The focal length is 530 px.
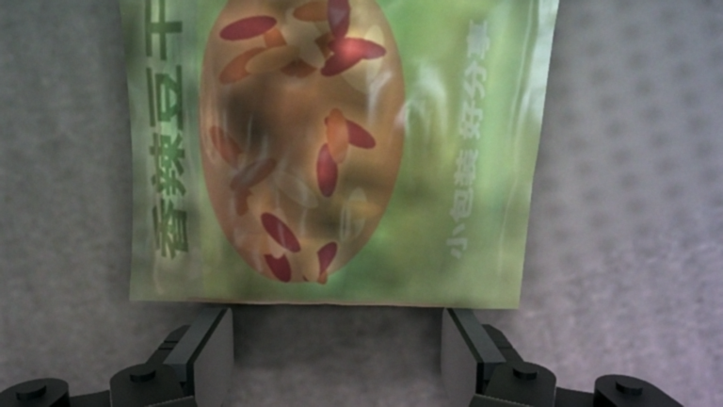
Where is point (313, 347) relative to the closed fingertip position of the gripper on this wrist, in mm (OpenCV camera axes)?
(-8, 3, 5)

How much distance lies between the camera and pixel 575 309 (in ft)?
0.51

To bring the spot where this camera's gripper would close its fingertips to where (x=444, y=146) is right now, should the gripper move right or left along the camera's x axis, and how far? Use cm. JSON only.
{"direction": "right", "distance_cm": 2.7}

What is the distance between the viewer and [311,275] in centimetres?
13.7

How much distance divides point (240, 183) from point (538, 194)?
82 millimetres

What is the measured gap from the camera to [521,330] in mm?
156

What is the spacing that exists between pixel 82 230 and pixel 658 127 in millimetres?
163

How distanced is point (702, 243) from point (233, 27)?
142 millimetres

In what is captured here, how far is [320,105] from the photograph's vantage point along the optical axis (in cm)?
12.5

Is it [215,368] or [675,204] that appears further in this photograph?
[675,204]

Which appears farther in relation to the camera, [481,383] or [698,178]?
[698,178]

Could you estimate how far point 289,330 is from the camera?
0.505 ft

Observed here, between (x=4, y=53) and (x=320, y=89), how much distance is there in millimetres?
86

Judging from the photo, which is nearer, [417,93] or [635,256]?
[417,93]

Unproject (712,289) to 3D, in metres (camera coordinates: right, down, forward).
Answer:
(0.103, 0.025, 0.156)

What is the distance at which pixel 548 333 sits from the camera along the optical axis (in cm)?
15.6

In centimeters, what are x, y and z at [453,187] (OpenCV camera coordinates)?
(2.3, -0.4, 13.4)

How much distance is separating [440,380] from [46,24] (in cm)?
14.7

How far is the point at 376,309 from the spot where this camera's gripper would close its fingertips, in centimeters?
1.4

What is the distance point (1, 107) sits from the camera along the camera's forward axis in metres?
0.14

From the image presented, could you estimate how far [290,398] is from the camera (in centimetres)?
15.7

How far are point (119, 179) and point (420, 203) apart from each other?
83mm

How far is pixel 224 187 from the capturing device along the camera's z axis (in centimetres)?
13.0

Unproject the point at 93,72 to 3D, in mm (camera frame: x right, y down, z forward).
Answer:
(-71, -35, 141)
